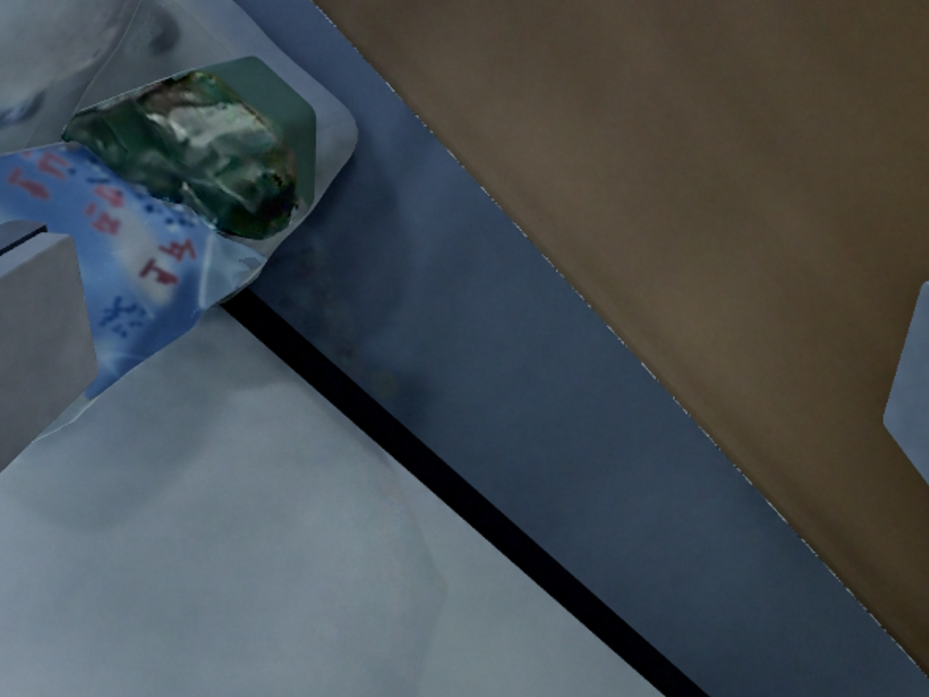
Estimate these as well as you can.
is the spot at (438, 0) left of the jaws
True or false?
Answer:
true
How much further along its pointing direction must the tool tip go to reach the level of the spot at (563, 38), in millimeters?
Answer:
95 mm
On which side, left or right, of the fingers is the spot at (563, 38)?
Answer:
right
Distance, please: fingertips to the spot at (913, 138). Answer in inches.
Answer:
4.6 in
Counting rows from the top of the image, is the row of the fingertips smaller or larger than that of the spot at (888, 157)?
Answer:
larger
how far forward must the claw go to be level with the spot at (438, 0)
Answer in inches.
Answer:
3.9 in
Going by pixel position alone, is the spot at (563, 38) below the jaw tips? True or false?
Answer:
false
